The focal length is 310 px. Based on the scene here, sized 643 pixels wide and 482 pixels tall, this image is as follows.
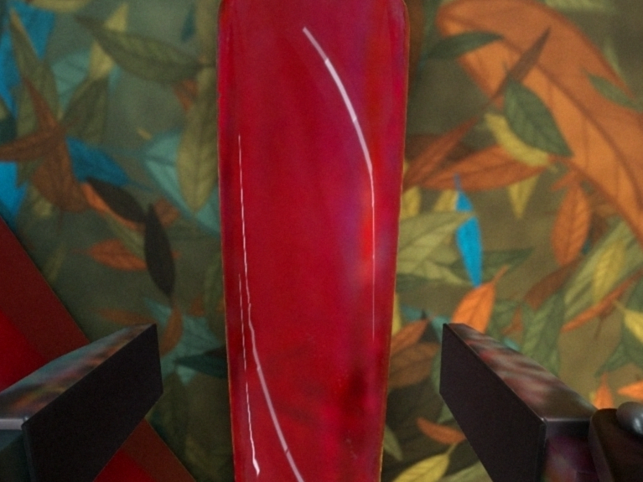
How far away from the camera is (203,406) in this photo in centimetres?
12.6

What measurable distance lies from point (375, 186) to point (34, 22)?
0.388ft

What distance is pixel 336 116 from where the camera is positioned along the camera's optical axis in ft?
0.232

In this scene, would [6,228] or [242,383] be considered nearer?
[242,383]

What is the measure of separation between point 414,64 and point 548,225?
0.074 metres

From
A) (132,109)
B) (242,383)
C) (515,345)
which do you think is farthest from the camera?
(515,345)

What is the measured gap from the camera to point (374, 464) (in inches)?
3.38

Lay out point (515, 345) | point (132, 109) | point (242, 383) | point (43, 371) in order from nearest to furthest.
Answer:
point (43, 371) < point (242, 383) < point (132, 109) < point (515, 345)

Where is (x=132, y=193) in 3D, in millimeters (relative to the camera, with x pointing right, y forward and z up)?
(-64, 106, 16)

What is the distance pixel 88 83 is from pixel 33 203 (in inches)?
1.92

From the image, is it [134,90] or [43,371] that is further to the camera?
[134,90]

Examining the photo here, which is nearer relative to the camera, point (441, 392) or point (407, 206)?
point (441, 392)

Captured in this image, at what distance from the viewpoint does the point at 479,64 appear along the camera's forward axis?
0.102 meters

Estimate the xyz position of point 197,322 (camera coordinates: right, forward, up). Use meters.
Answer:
(-0.046, 0.116, -0.030)

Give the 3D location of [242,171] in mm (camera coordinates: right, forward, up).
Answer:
(-18, 72, 16)

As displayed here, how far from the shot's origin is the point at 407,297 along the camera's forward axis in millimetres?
116

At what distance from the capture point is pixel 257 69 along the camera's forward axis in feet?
0.237

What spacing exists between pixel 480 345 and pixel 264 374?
0.049m

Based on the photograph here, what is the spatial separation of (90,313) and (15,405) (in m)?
0.083

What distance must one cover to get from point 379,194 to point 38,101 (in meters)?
0.117

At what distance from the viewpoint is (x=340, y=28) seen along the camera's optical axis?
0.240ft

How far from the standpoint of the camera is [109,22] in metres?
0.094

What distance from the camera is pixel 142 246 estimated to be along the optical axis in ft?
0.363
